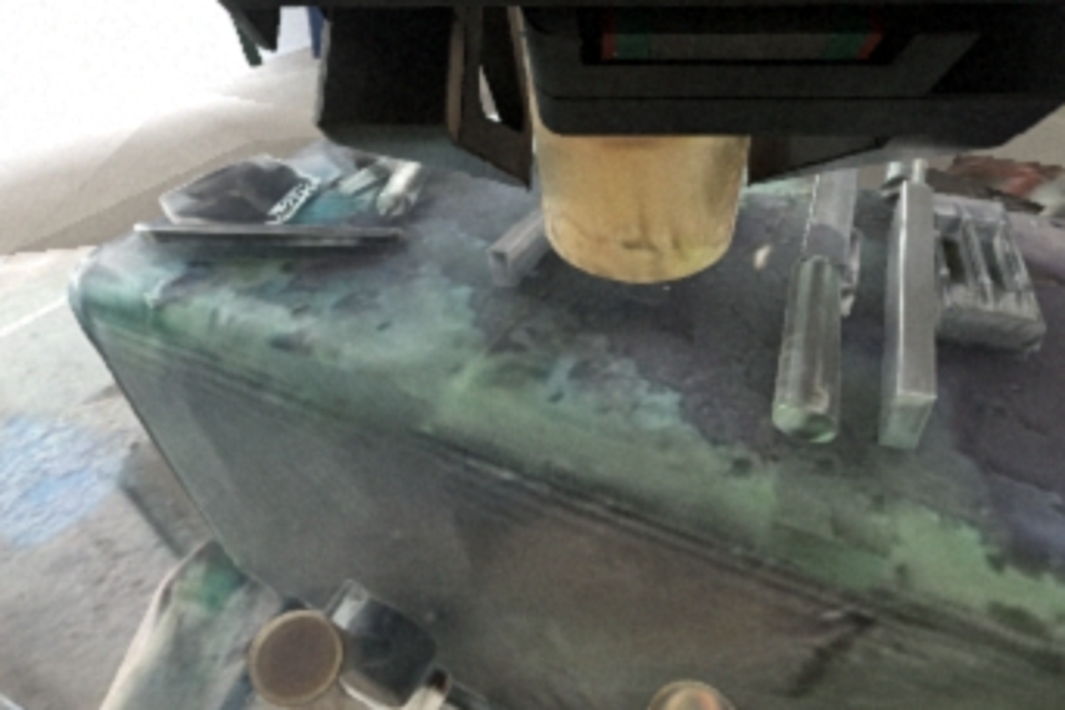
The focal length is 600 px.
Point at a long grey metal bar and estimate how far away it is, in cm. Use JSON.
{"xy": [811, 328], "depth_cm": 14.6}
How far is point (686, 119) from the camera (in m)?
0.08
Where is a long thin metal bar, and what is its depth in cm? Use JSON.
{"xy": [228, 235], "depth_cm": 20.6}
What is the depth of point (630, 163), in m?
0.13
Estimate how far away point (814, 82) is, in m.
0.07
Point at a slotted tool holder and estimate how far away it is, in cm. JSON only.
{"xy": [1001, 319], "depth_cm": 15.1}
